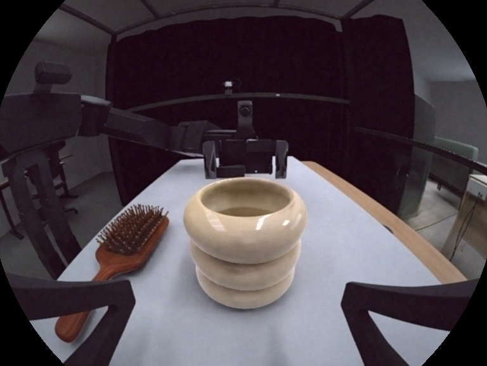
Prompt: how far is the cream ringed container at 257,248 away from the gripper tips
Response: Roughly 4.2 cm.

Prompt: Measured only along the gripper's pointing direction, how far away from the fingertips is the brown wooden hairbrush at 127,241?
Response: Roughly 12.1 cm.

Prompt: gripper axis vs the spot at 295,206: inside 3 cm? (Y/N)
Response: N.

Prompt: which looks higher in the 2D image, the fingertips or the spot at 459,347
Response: The fingertips.

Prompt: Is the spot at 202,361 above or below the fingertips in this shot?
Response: Below.

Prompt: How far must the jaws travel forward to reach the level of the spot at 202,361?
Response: Roughly 2.0 cm.

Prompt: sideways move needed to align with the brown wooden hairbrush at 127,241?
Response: 14.6 cm to the left.

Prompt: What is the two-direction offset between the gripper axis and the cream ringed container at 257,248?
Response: 1.1 cm to the right / 1.2 cm up.

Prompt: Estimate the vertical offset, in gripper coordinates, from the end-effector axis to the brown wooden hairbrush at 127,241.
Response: 2.6 cm down.

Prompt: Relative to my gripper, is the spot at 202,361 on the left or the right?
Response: Left.

